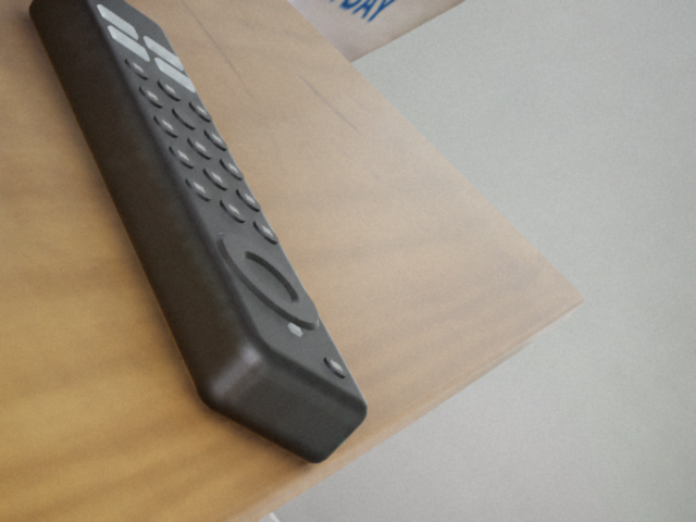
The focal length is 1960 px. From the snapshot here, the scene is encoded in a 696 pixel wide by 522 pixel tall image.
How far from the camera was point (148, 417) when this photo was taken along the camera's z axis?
32.1 centimetres

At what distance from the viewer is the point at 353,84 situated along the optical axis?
2.232 ft

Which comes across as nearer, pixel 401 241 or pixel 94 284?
pixel 94 284

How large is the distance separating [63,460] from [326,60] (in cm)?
40.6

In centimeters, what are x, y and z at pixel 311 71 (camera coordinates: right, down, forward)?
(-1.2, -6.2, 64.3)

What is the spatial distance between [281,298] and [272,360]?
2.6 centimetres

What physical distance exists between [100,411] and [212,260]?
0.183ft

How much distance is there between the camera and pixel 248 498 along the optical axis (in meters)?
0.325

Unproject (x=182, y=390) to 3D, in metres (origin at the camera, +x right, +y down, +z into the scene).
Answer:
(-0.029, 0.023, 0.341)

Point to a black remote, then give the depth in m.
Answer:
(271,388), 0.342 m

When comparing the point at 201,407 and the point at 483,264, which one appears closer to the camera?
the point at 201,407

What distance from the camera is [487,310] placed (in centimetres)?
56.2

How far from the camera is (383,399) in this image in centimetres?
42.3

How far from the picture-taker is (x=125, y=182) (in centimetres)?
38.7

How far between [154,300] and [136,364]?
33 millimetres

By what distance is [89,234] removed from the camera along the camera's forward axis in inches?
14.47

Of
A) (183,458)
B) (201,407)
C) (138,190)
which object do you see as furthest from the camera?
(138,190)

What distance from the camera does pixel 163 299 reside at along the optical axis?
0.361 m
